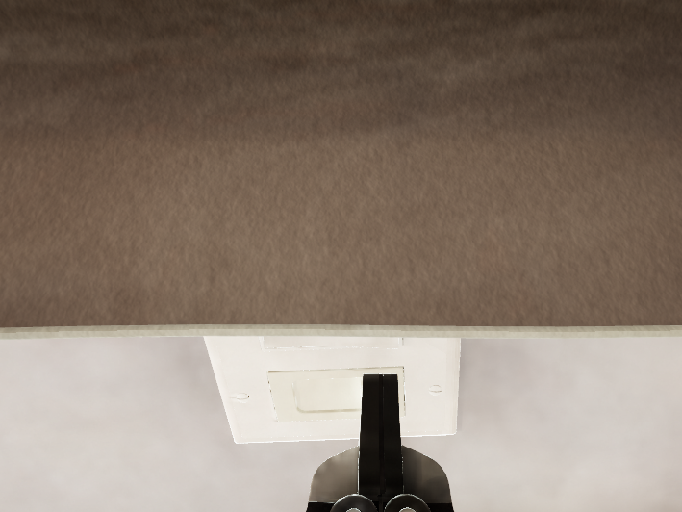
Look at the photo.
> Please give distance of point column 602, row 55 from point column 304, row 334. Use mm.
133 millimeters
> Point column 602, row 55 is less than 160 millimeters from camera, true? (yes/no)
yes
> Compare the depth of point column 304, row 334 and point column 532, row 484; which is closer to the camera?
point column 304, row 334
